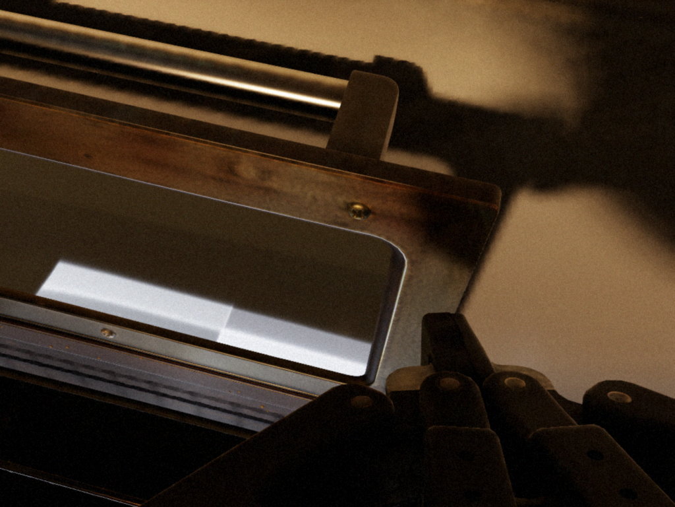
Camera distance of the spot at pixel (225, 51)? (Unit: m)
It's about 0.258 m away.

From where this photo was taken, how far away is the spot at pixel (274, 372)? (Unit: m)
The depth is 0.339 m.

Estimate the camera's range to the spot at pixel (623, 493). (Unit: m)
Estimated at 0.087 m.

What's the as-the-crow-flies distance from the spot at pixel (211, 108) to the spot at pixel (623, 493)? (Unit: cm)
Roughly 24.5 cm.

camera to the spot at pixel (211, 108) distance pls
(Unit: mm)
That's 288 mm.

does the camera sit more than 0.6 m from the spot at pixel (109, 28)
No.

